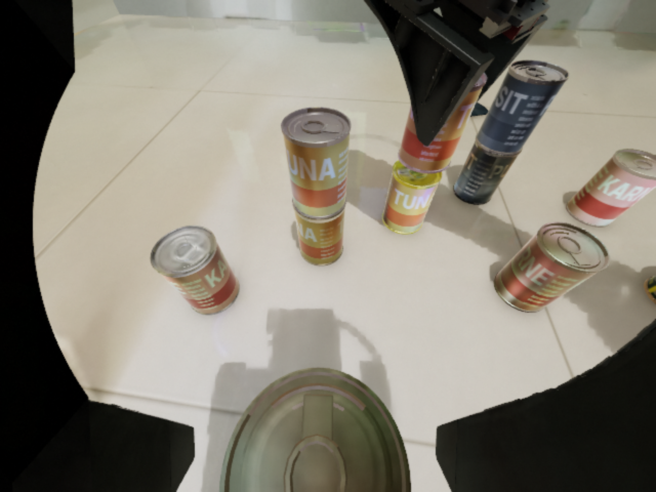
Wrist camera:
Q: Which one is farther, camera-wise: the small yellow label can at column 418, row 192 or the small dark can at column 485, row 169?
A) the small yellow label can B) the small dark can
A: B) the small dark can
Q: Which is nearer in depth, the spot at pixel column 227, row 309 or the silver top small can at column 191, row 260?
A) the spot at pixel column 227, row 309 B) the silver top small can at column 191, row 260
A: B) the silver top small can at column 191, row 260
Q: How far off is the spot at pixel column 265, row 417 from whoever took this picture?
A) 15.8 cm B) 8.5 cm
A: B) 8.5 cm
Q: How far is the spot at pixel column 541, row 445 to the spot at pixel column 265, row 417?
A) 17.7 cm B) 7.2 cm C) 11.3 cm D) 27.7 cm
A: B) 7.2 cm
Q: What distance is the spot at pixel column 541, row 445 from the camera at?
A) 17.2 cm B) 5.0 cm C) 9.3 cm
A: B) 5.0 cm
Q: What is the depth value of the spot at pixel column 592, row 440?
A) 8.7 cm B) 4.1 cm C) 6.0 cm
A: B) 4.1 cm
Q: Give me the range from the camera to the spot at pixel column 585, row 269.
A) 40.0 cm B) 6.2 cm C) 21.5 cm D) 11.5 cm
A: C) 21.5 cm
